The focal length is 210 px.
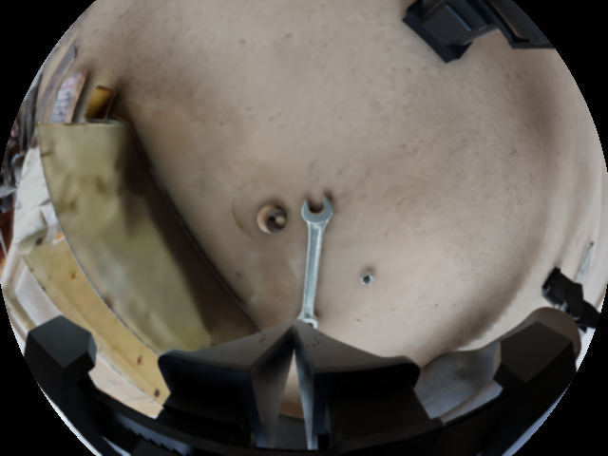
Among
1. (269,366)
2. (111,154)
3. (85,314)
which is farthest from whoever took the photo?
(85,314)

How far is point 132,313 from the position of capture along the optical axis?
9.9 centimetres

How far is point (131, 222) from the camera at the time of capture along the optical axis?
125mm

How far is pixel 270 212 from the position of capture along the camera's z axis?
0.177 m

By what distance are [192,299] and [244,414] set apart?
0.464 feet

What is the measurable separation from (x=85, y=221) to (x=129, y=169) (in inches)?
2.75

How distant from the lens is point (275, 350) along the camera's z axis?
0.065m

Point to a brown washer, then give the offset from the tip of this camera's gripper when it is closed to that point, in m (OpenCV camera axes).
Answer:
[262,216], offset (-0.030, -0.066, 0.065)

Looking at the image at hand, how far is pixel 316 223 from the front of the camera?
18.0 centimetres

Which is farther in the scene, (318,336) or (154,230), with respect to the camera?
(154,230)

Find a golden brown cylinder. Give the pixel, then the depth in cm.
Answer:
(98, 104), 11.2 cm

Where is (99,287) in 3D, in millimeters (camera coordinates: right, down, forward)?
(-123, 36, 82)

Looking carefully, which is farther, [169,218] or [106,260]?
[169,218]

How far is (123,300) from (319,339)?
4.89 inches

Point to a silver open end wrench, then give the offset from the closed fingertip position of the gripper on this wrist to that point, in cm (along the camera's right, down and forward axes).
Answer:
(313, 256), offset (1.3, -3.0, 8.1)

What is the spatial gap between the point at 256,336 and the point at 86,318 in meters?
0.270

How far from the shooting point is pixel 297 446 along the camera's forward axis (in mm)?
184

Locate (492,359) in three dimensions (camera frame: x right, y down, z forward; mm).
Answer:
(363, 254, 237)

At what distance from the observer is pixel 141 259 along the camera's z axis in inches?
4.87

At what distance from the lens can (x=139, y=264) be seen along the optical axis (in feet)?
0.395
